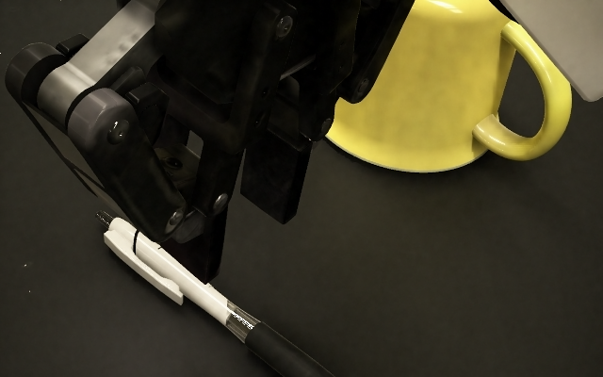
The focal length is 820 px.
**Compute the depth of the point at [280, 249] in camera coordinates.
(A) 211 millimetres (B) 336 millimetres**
B

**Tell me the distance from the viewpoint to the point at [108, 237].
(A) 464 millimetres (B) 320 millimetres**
B

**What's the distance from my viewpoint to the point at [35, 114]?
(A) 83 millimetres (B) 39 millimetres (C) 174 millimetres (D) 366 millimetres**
C

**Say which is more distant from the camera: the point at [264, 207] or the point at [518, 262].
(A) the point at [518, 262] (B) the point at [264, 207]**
A

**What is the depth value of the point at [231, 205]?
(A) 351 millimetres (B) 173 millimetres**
A

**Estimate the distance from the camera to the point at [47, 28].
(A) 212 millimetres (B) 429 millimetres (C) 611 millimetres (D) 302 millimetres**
B

